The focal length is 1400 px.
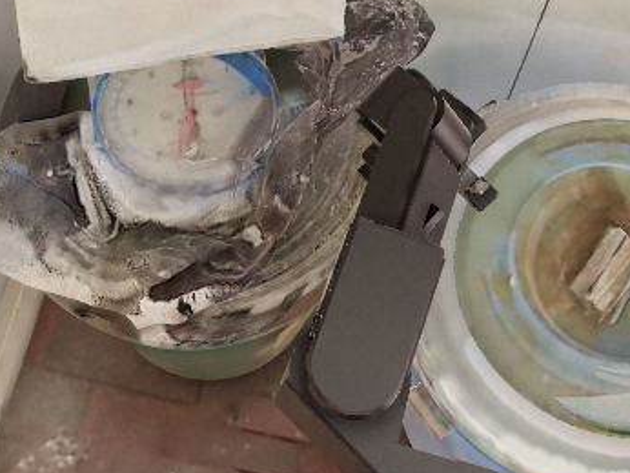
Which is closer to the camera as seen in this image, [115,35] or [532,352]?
[115,35]

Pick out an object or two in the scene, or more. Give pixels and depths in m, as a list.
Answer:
- black crumpled plastic bag (193, 244): 1.514 m

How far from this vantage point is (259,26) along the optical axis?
4.376ft

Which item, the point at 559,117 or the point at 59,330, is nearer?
the point at 559,117

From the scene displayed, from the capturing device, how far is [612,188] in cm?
153.8

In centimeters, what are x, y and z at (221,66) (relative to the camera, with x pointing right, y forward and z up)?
(-9.7, 143.3, 17.5)

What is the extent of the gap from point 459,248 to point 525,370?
14.8 cm

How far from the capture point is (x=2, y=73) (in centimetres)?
164.6

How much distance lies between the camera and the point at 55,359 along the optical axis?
204.2 centimetres

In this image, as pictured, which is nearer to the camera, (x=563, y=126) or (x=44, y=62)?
(x=44, y=62)

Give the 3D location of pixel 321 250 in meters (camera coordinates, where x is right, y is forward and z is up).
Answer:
(0.007, 1.534, -0.015)

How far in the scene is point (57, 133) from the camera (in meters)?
1.547

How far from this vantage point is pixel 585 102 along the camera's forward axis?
62.47 inches

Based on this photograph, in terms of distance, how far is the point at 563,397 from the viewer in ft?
4.726

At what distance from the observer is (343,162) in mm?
1577

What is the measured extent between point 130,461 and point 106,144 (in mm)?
669

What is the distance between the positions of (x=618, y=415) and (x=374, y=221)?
0.390m

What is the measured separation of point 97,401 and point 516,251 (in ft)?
2.559
